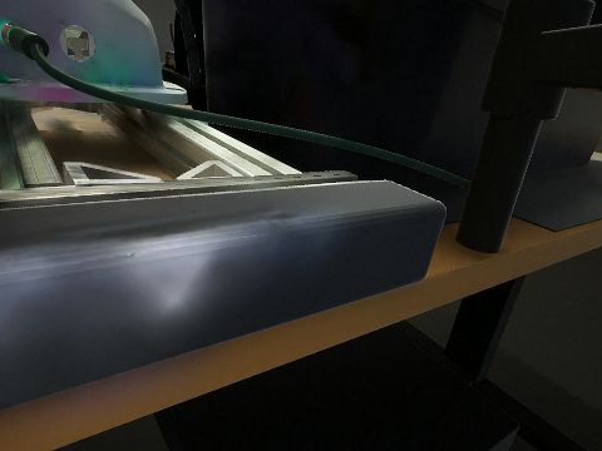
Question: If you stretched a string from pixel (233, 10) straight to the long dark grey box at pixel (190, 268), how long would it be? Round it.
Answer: 36 cm

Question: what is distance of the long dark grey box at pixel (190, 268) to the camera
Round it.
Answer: 12 cm

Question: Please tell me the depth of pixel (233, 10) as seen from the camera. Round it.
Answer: 40 cm

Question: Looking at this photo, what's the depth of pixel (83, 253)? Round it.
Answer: 10 cm

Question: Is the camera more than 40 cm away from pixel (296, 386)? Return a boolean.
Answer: true

